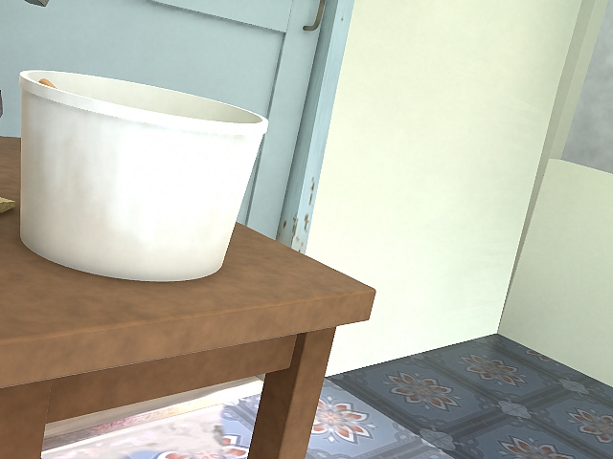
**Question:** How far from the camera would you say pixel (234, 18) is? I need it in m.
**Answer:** Looks like 1.60 m.

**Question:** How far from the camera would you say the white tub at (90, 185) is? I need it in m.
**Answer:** Looks like 0.53 m.

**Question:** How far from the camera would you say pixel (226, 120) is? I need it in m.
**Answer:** Looks like 0.68 m.

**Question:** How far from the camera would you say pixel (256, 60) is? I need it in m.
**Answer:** Looks like 1.69 m.

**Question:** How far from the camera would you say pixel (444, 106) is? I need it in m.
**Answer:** Looks like 2.19 m.

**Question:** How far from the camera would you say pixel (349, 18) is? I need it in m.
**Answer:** Looks like 1.79 m.

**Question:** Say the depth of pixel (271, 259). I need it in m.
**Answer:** Close to 0.69 m.

